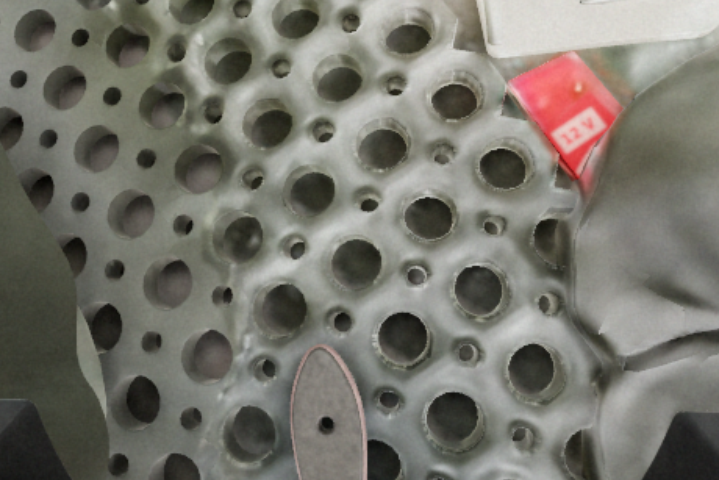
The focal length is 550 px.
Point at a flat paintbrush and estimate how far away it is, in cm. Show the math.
Position in the image: (332, 451)
Endpoints: (290, 423), (365, 423)
Size in the image = 365 - 290 = 75 px
Actual size ≈ 3.0 cm
Depth = focal length * actual size / size in the image = 550 * 3.0 / 75 = 22.0 cm
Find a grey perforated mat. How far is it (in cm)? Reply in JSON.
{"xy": [107, 94], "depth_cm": 27.1}
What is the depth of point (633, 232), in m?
0.187
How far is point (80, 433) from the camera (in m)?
0.144
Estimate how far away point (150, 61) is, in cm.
26.6
